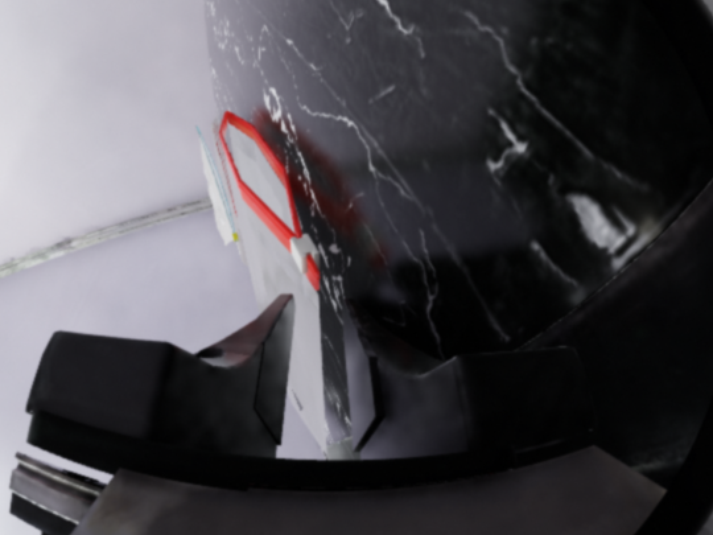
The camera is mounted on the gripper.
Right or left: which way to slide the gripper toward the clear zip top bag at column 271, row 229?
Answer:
Left.
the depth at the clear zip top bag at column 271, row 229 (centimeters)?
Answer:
17cm.
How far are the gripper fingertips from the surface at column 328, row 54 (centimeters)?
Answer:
10cm.
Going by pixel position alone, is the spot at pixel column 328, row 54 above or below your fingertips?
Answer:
Above.
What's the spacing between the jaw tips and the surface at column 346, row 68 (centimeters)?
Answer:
9cm.
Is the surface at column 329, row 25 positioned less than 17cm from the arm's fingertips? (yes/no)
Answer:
Yes.
